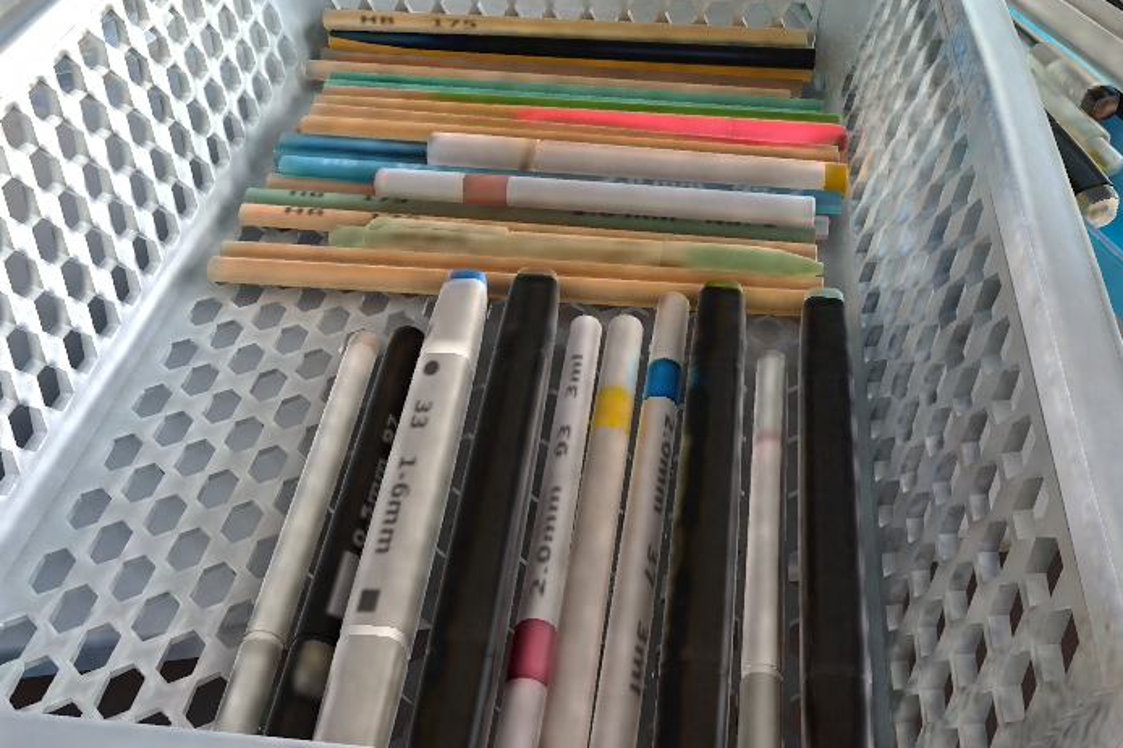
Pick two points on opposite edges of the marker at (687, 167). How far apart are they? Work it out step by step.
Actual span ≈ 13.0 cm
Endpoints: (427, 145), (847, 182)
Span in the image = √((847 - 427)² + (182 - 145)²) = 422 px
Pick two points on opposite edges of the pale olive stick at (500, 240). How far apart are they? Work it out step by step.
Actual span ≈ 14.2 cm
Endpoints: (330, 230), (811, 260)
Span in the image = √((811 - 330)² + (260 - 230)²) = 482 px
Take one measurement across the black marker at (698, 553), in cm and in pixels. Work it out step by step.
Actual span ≈ 1.4 cm
Endpoints: (670, 551), (737, 557)
Span in the image = √((737 - 670)² + (557 - 551)²) = 67 px
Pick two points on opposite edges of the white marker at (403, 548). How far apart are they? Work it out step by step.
Actual span ≈ 1.5 cm
Endpoints: (365, 539), (433, 556)
Span in the image = √((433 - 365)² + (556 - 539)²) = 70 px
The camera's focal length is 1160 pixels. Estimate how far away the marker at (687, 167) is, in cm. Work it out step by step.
Distance from the camera = focal length × actual span / span in the image = 1160 × 13.0 / 422 = 35.7 cm
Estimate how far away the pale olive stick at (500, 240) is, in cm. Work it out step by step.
Distance from the camera = focal length × actual span / span in the image = 1160 × 14.2 / 482 = 34.2 cm
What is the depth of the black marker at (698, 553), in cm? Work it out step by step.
Distance from the camera = focal length × actual span / span in the image = 1160 × 1.4 / 67 = 24.2 cm
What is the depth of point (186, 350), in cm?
31.7
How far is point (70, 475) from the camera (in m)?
0.279
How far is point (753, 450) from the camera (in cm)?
27.8
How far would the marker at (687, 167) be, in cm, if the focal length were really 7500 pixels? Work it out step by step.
Distance from the camera = focal length × actual span / span in the image = 7500 × 13.0 / 422 = 231.0 cm
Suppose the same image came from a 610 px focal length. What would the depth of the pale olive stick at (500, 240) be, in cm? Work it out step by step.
Distance from the camera = focal length × actual span / span in the image = 610 × 14.2 / 482 = 18.0 cm
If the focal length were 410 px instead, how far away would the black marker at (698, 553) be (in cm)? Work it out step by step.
Distance from the camera = focal length × actual span / span in the image = 410 × 1.4 / 67 = 8.6 cm
